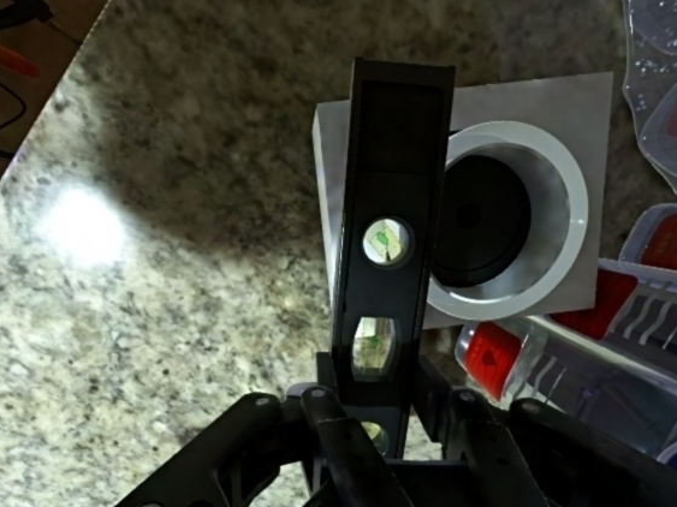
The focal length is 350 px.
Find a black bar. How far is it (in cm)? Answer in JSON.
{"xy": [393, 106], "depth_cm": 13.7}
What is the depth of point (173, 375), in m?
0.294
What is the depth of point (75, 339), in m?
0.282
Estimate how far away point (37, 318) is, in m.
0.277
